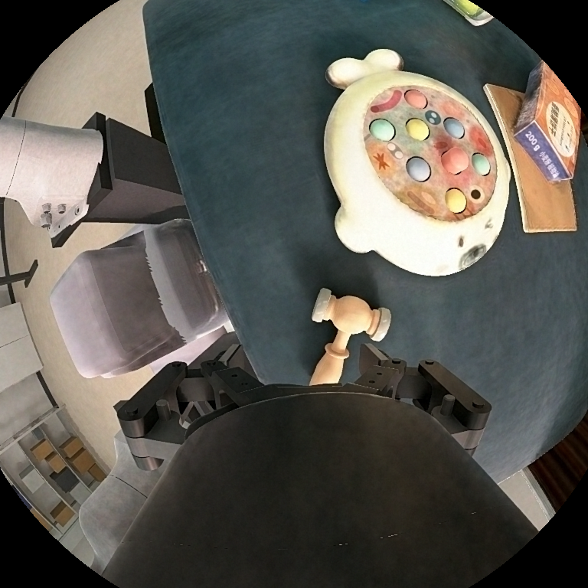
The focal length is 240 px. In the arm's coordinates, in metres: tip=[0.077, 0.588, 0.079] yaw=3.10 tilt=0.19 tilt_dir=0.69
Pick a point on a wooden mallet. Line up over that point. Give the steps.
Wooden mallet: pixel (349, 315)
Where the gripper would land: (311, 318)
Error right in the image: about 0.037 m
Error up in the image: about 0.016 m
Image right, in the arm's axes = (cos(yaw), sin(yaw)) = (cos(3.10), sin(3.10)) = (-0.999, 0.042)
Image up, in the arm's axes = (-sin(yaw), cos(yaw)) = (-0.042, -0.999)
Move = error right * image right + error up * image up = 0.037 * (-0.999, 0.042) + 0.016 * (-0.042, -0.999) = (-0.038, -0.014) m
Goal = tip + move = (0.077, 0.588) + (-0.038, -0.014) = (0.039, 0.574) m
Length of the move = sqrt((-0.038)^2 + (-0.014)^2) = 0.040 m
Already lined up (within 0.02 m)? 0.040 >= 0.02, so no
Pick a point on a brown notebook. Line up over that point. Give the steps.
Brown notebook: pixel (540, 195)
Where the gripper would land: (311, 318)
Error right in the image: about 0.306 m
Error up in the image: about 0.170 m
Image right, in the arm's axes = (cos(yaw), sin(yaw)) = (cos(3.10), sin(3.10)) = (-0.999, 0.042)
Image up, in the arm's axes = (-sin(yaw), cos(yaw)) = (-0.042, -0.999)
Move = error right * image right + error up * image up = 0.306 * (-0.999, 0.042) + 0.170 * (-0.042, -0.999) = (-0.313, -0.157) m
Goal = tip + move = (0.077, 0.588) + (-0.313, -0.157) = (-0.236, 0.431) m
Length of the move = sqrt((-0.313)^2 + (-0.157)^2) = 0.350 m
Already lined up (within 0.02 m)? 0.350 >= 0.02, so no
